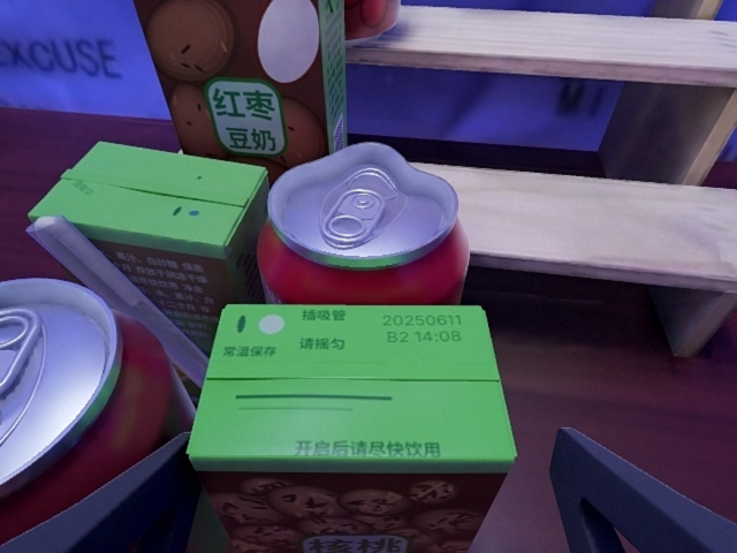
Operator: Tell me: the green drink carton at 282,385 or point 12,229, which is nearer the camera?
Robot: green drink carton at 282,385
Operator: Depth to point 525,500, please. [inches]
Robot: 7.2
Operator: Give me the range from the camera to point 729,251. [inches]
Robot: 7.9
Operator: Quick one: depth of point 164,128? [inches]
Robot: 15.6
